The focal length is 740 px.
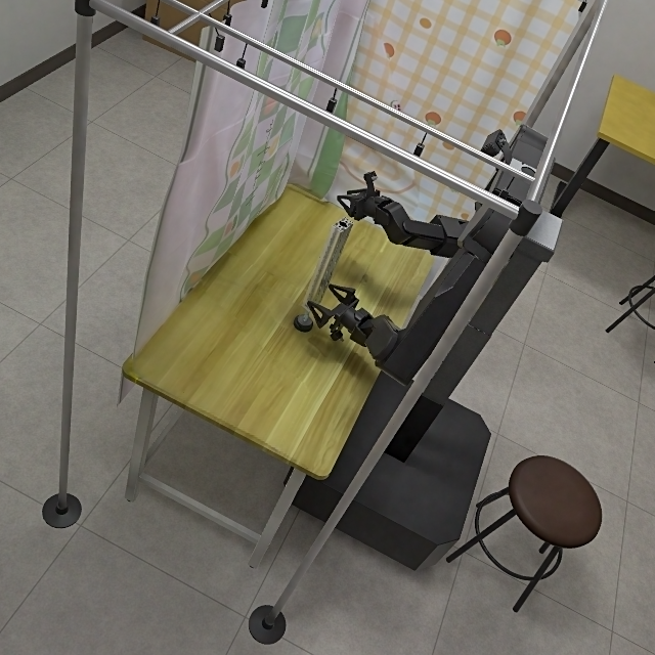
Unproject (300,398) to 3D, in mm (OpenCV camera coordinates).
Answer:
(-73, 193, 1991)

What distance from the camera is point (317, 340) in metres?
2.147

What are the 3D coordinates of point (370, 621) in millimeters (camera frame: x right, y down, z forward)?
(143, 968, 2418)

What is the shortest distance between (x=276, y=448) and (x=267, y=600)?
761 mm

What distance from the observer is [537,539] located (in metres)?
2.815

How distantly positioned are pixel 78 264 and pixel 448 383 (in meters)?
1.170

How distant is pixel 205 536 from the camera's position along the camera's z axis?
2.445 meters

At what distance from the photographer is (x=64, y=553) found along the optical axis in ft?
7.486

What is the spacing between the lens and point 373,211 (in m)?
2.102

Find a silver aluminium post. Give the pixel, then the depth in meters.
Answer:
(325, 260), 1.940 meters

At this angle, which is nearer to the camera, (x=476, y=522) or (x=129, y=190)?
(x=476, y=522)

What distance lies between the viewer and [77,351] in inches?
109.21

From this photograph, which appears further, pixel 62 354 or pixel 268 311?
pixel 62 354

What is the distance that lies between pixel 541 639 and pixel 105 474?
63.22 inches

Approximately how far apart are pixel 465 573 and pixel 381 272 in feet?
3.699

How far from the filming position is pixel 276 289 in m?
2.235

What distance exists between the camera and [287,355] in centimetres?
207.6

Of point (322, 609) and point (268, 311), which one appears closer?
point (268, 311)
